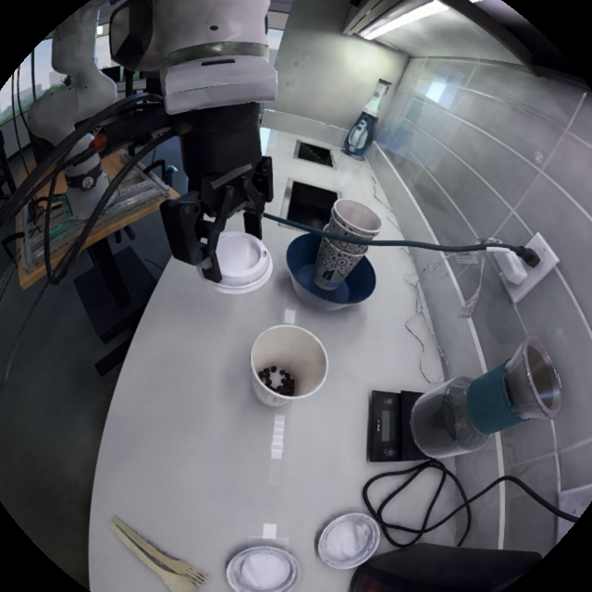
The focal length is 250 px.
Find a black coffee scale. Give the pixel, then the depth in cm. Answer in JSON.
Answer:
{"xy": [398, 431], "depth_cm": 33.3}

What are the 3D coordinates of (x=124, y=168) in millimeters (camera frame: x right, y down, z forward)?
(-95, -70, 102)

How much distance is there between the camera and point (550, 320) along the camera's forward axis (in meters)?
0.23

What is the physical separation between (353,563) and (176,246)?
0.45m

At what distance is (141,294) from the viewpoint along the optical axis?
1.14 metres

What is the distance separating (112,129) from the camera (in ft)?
0.44

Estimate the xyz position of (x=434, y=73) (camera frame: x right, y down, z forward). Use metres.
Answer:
(0.510, -0.820, 0.548)

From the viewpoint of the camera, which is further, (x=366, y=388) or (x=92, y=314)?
(x=92, y=314)

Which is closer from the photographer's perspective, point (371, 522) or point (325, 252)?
point (371, 522)

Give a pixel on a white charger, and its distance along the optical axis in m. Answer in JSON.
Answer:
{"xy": [515, 269], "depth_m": 0.278}

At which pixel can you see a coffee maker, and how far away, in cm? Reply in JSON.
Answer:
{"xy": [539, 365], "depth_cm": 20.8}

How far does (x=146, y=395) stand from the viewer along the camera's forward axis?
29.1 centimetres

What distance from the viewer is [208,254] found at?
0.710ft

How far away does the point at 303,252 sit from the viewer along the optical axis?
19.54 inches

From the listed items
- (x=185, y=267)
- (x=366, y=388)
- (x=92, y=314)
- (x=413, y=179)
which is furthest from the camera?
(x=92, y=314)

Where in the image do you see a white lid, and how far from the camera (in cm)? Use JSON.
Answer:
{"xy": [236, 245], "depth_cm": 28.6}

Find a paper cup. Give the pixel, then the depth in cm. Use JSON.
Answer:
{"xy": [292, 347], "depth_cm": 31.9}

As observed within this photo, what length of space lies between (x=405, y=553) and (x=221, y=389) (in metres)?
0.38

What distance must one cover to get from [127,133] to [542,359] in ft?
1.73

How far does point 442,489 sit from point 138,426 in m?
0.50

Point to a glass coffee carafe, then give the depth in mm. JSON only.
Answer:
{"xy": [476, 413], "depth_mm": 232}

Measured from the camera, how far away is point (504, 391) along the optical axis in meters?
0.20

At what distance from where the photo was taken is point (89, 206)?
503 millimetres
